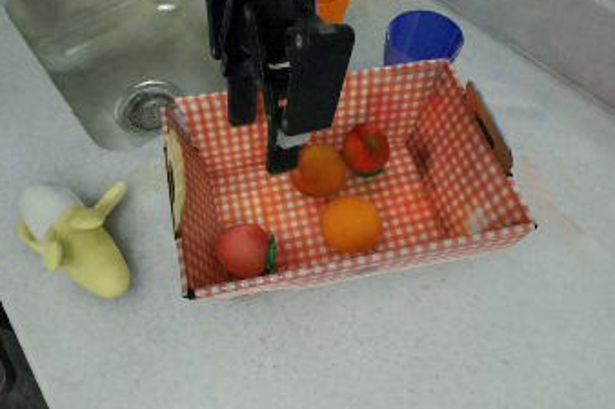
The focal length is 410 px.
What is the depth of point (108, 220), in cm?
41.3
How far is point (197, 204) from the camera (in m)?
0.353
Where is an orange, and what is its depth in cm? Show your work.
Pixel: (317, 166)
Edge pixels: (306, 196), (332, 148)
Apparent size = sqrt((332 - 306)**2 + (196 - 148)**2) = 55 px
True size ~ 5.3 cm
Distance from the camera = focal length * true size / apparent size = 410 * 5.3 / 55 = 39.5 cm
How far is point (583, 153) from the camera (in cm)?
43.3
